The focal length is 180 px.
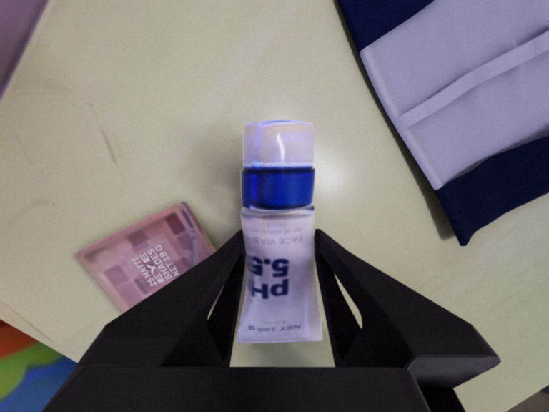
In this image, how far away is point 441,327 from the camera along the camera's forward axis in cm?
4.1

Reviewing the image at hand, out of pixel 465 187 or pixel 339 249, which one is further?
pixel 465 187

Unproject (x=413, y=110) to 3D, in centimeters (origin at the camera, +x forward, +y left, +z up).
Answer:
(13.0, -10.3, 7.1)

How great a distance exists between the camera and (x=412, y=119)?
13.2 cm

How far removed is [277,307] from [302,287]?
0.069 ft

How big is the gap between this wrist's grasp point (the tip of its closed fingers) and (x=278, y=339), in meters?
0.09

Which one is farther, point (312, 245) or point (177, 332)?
point (312, 245)

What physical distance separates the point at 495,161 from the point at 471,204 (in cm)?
3.7

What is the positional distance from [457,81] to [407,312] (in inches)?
6.81

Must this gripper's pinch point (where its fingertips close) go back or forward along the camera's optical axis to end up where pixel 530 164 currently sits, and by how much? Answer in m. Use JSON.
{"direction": "forward", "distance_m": 0.019}

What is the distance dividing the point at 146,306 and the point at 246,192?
59 mm

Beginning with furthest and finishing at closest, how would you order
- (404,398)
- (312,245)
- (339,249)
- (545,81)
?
(545,81), (312,245), (339,249), (404,398)

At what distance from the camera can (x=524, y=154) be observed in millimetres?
134

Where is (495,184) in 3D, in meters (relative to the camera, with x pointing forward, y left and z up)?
(0.144, -0.181, 0.018)

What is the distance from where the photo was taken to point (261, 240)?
94mm

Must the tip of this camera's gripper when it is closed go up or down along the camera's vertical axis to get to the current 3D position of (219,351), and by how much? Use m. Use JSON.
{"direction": "down", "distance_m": 0.045}

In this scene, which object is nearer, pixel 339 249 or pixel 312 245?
pixel 339 249

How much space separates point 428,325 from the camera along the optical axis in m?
0.04

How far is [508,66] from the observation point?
120 mm

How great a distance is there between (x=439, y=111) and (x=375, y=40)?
0.07 metres

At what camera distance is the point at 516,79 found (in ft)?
0.43

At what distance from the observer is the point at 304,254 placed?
0.10 metres

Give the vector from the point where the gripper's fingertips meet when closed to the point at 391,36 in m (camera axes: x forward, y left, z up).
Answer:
(0.009, -0.079, 0.140)

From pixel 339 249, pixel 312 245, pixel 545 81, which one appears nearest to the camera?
pixel 339 249

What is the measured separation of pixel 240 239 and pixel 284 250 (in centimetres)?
2.5

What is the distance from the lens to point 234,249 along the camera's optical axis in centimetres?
8.5

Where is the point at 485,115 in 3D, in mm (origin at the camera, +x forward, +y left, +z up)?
(136, -163, 70)
